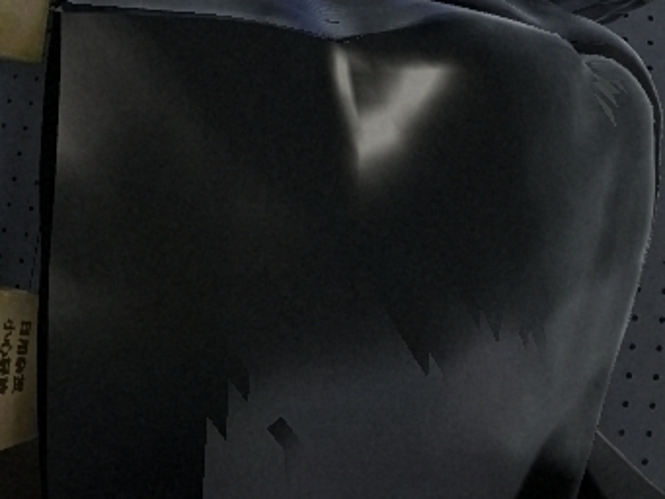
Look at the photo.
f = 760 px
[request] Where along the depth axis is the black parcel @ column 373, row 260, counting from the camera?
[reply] approx. 4.3 centimeters
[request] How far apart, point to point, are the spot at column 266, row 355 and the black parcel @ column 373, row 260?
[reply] approx. 0.8 centimeters
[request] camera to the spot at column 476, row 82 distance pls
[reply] approx. 4.4 centimeters
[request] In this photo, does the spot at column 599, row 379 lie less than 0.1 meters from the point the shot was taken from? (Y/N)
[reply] Y
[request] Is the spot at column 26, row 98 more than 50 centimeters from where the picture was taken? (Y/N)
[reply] Y
